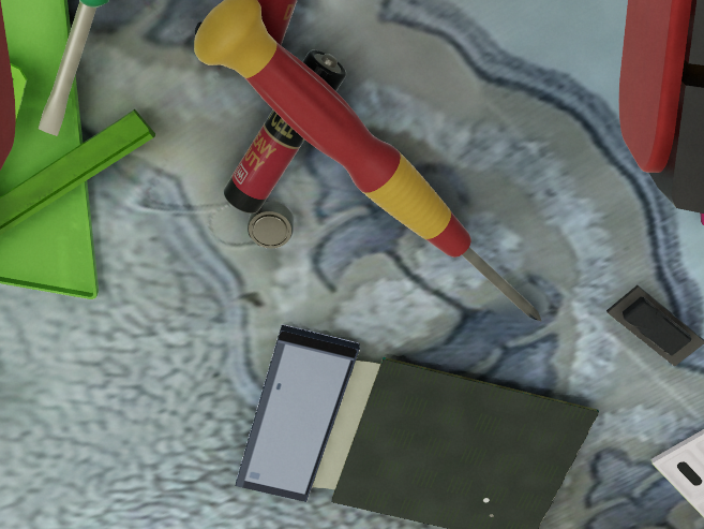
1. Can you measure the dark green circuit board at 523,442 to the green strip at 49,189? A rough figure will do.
Best guess: 0.15 meters.
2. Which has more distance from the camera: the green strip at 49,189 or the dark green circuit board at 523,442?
I think the dark green circuit board.
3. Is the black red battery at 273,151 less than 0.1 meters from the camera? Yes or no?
no
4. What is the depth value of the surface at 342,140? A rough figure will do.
0.22 meters or so.
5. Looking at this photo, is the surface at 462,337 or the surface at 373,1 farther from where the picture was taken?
I think the surface at 462,337.
